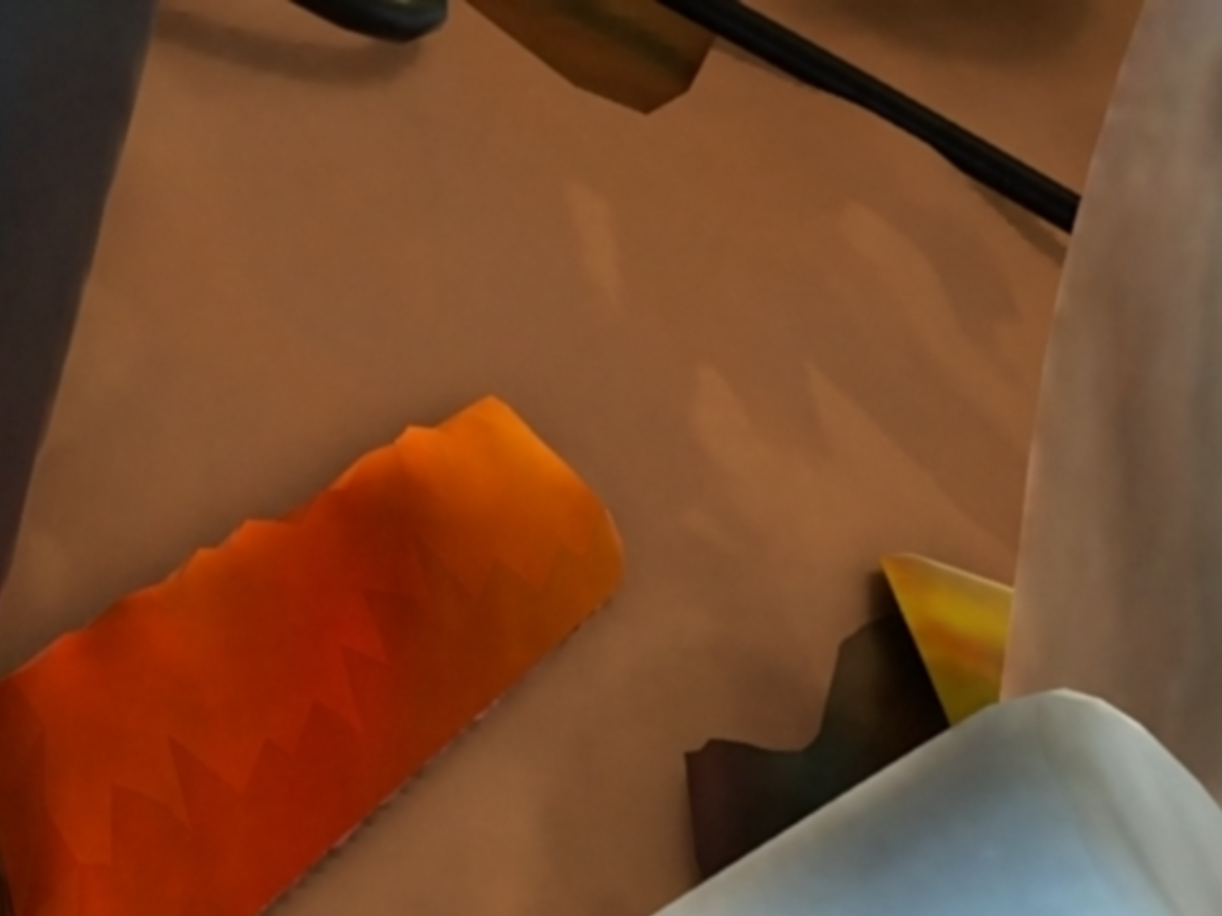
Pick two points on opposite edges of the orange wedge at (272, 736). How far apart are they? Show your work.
Physical size ≈ 2.6 cm
Opposite edges: (141, 590), (354, 828)
Size in the image = √((354 - 141)² + (828 - 590)²) = 319 px
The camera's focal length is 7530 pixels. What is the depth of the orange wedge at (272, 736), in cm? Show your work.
Distance from the camera = focal length × physical size / size in the image = 7530 × 2.6 / 319 = 61.4 cm
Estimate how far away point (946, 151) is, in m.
0.728
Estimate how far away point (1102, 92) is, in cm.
75.3
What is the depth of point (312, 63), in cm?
67.4
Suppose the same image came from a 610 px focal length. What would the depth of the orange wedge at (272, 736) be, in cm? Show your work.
Distance from the camera = focal length × physical size / size in the image = 610 × 2.6 / 319 = 5.0 cm
